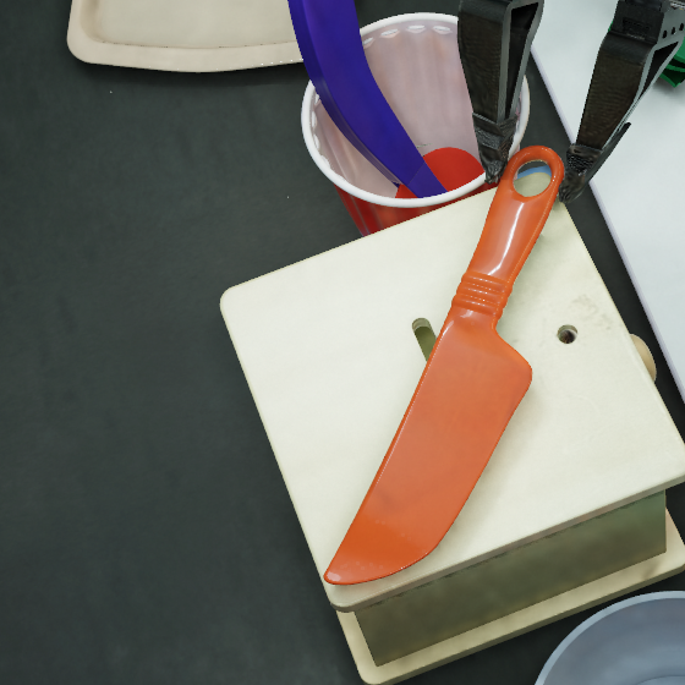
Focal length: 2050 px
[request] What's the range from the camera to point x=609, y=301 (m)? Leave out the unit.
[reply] 0.832
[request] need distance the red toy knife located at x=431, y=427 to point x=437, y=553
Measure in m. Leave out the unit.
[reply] 0.049
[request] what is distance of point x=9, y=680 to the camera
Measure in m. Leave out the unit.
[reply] 0.914
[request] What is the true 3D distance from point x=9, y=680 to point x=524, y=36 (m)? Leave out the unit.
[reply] 0.361
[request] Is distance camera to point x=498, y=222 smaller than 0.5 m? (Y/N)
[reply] N
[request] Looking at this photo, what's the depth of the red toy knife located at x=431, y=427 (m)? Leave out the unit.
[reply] 0.804
